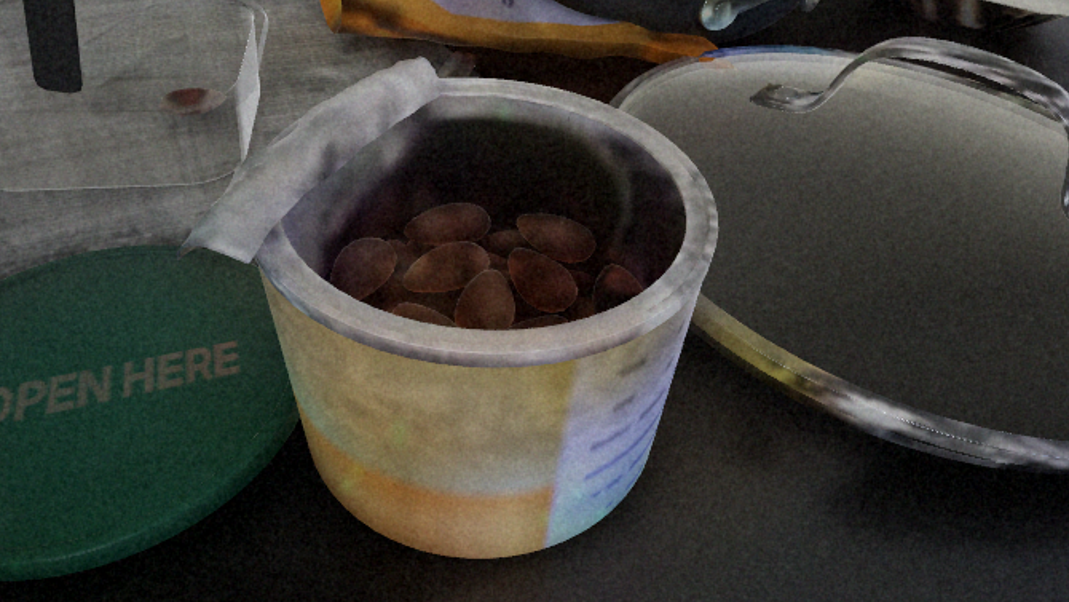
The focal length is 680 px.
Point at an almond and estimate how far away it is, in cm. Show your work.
Pixel: (557, 243)
Edge pixels: (518, 217), (591, 253)
Size in the image = √((591 - 518)² + (253 - 217)²) = 81 px
Actual size ≈ 2.0 cm
Distance = focal length · actual size / size in the image = 680 · 2.0 / 81 = 16.8 cm
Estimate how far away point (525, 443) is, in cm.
10.9
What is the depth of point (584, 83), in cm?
28.8
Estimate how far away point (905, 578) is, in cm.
14.0
